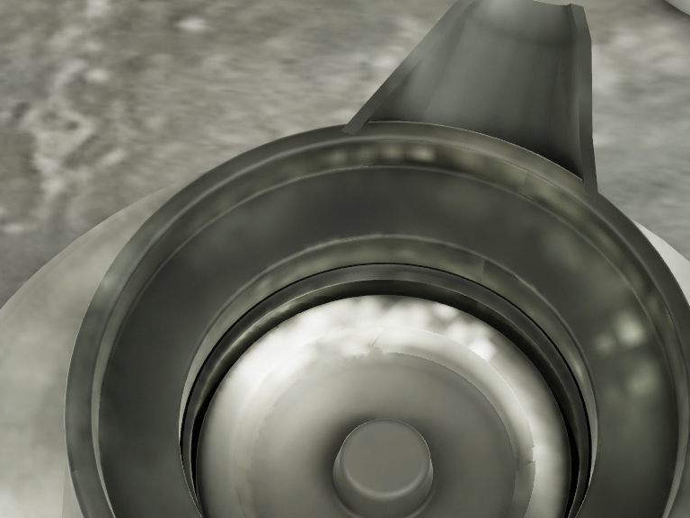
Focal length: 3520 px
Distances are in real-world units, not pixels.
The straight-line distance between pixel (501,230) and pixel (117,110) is 19.9 cm.
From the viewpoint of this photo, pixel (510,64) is 57.7 cm away.
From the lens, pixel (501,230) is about 55.5 cm away.
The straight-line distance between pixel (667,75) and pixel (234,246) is 21.8 cm.
